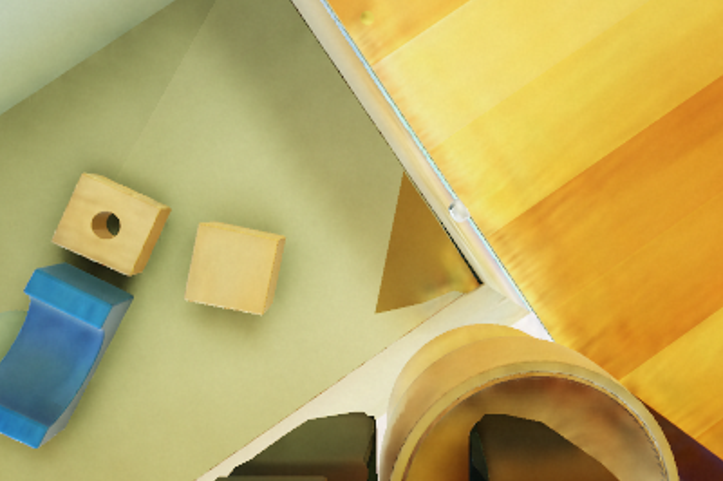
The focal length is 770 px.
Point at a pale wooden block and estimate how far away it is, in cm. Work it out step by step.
Pixel: (150, 219)
Opposite edges: (94, 261), (128, 188)
Span in the image = sqrt((128 - 94)^2 + (261 - 188)^2) = 81 px
Real span: about 3.0 cm
Distance = focal length * real span / span in the image = 770 * 3.0 / 81 = 28.5 cm
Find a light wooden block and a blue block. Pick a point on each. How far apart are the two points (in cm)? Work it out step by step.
Light wooden block: pixel (225, 252), depth: about 28.0 cm
Blue block: pixel (65, 322), depth: about 29.0 cm
Gap across the image: about 6.8 cm
Depth gap = 29.0 - 28.0 = 1.0 cm
Distance = sqrt(gap across the image^2 + depth gap^2) = sqrt(6.8^2 + 1.0^2) = 6.9 cm
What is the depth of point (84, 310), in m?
0.28
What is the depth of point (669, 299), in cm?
23.6
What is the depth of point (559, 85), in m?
0.23
